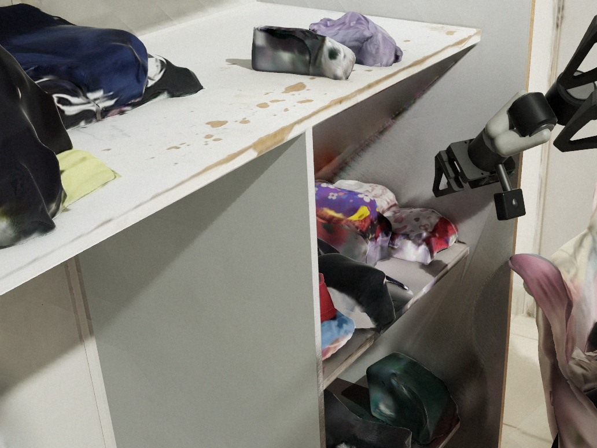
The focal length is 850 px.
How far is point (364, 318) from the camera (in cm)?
130.8
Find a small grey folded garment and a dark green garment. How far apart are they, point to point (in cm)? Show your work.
Small grey folded garment: at (305, 56), depth ≈ 113.1 cm
Dark green garment: at (406, 406), depth ≈ 169.6 cm
Offset across the image ≈ 57.0 cm
Depth offset = 169.6 - 113.1 = 56.5 cm
Straight-line distance = √(offset across the image² + depth offset²) = √(57.0² + 56.5²) = 80.3 cm
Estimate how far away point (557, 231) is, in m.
2.768
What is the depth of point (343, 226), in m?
1.465
